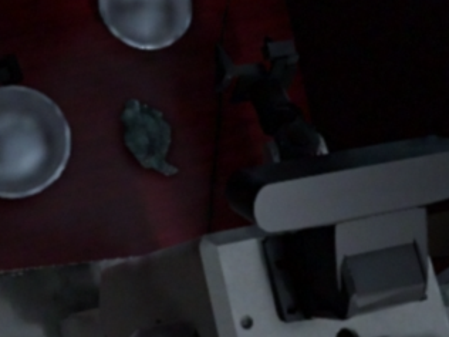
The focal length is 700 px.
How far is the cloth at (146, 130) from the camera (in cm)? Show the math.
Real size ≈ 11.6 cm
Endpoints: (141, 105), (154, 168)
Apparent size = sqrt((154 - 141)^2 + (168 - 105)^2) = 64 px
Distance = focal length * real size / apparent size = 700 * 11.6 / 64 = 126.9 cm
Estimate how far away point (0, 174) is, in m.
1.16
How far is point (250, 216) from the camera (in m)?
0.43
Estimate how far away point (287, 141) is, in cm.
103.1
